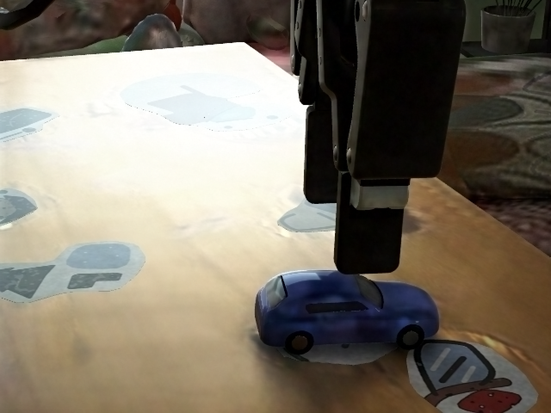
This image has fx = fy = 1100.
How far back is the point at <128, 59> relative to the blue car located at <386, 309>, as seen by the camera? 34.7 centimetres
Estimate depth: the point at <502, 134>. 168.1 centimetres
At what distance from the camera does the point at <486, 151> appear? 166.6 centimetres
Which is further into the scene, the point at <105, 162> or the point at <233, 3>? The point at <233, 3>
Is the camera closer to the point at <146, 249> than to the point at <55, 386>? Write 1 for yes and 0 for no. 0
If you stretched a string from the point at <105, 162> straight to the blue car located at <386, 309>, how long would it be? 22.2 centimetres
